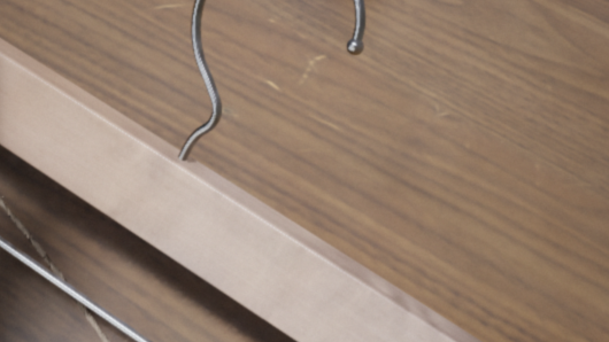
[request] Find the depth of the point at x=315, y=223.
[reply] About 33.0 cm.
[request] So is the point at x=245, y=316 further from the camera than 50 cm, would you say? Reply YES or NO.
[reply] NO
[request] How far is it from the point at x=29, y=274 over to the point at x=133, y=277?
[reply] I get 4.0 cm.
[request] Is the point at x=133, y=277 or the point at x=120, y=325 the nearer one?
[reply] The point at x=120, y=325 is closest.
[request] Distance, the point at x=120, y=325 to the point at x=315, y=223?
[reply] I get 9.6 cm.
